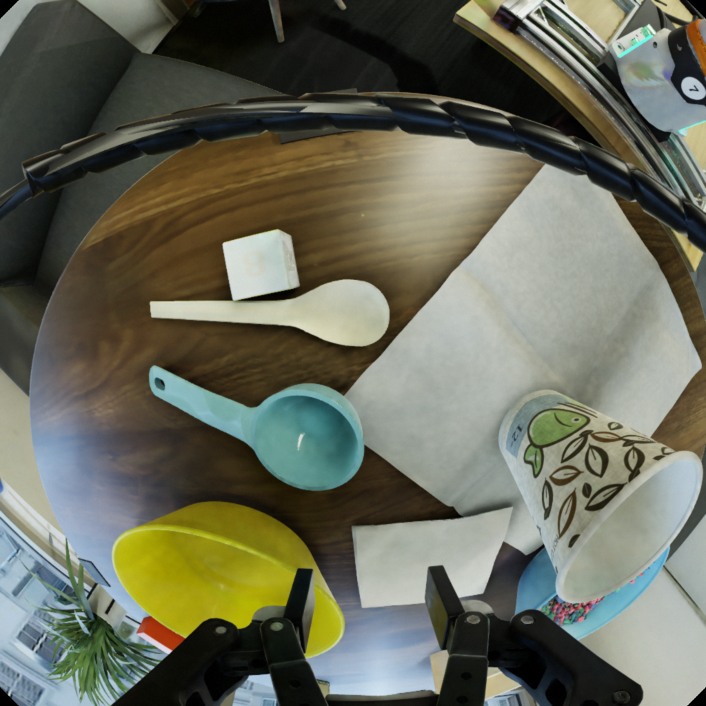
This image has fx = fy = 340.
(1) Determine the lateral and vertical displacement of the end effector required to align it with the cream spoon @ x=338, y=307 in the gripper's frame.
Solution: 16 mm to the left and 132 mm up.
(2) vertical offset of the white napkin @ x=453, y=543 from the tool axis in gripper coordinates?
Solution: 41 mm down.
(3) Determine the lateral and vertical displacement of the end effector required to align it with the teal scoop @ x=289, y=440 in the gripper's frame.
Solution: 47 mm to the left and 54 mm up.
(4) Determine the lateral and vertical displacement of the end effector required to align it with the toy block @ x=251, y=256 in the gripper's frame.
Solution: 55 mm to the left and 152 mm up.
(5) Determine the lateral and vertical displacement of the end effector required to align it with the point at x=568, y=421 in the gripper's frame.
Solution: 102 mm to the right and 71 mm up.
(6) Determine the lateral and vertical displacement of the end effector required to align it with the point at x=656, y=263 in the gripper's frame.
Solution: 213 mm to the right and 172 mm up.
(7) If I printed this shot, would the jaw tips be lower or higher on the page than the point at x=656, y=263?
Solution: Lower.
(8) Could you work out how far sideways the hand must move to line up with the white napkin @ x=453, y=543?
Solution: 71 mm to the right.
